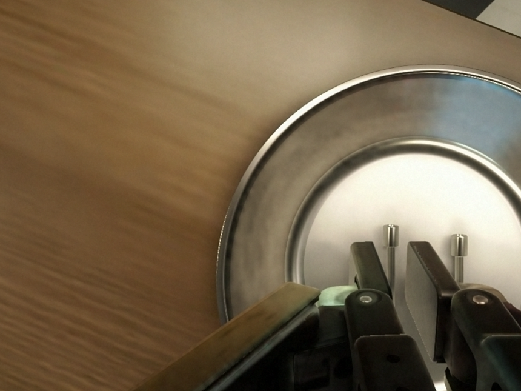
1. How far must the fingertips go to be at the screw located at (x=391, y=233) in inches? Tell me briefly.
approx 0.5 in
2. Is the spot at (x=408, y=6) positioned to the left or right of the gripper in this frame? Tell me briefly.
Right, as far as I can tell.
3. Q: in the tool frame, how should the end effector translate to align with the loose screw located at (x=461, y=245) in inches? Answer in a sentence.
Move 1.1 in to the right and 0.1 in up.
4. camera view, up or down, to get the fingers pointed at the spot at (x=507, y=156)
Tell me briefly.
In the picture, up.
